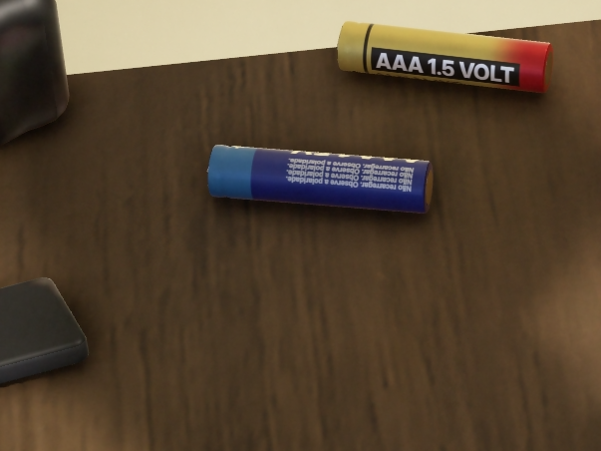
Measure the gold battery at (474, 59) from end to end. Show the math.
True size ≈ 4.5 cm
Endpoints: (337, 44), (552, 68)
Apparent size = √((552 − 337)² + (68 − 44)²) = 216 px
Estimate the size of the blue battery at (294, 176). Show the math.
True size ≈ 4.5 cm
Endpoints: (207, 169), (432, 187)
Apparent size = √((432 − 207)² + (187 − 169)²) = 226 px
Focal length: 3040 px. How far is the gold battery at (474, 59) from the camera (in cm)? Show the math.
Distance = focal length × true size / apparent size = 3040 × 4.5 / 216 = 63.3 cm
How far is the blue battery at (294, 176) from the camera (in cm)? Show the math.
Distance = focal length × true size / apparent size = 3040 × 4.5 / 226 = 60.5 cm
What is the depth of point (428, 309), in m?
0.575
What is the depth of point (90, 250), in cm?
59.3
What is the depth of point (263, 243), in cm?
59.2
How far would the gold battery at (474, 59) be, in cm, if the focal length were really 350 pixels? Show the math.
Distance = focal length × true size / apparent size = 350 × 4.5 / 216 = 7.3 cm
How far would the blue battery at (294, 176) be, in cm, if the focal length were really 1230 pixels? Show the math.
Distance = focal length × true size / apparent size = 1230 × 4.5 / 226 = 24.5 cm
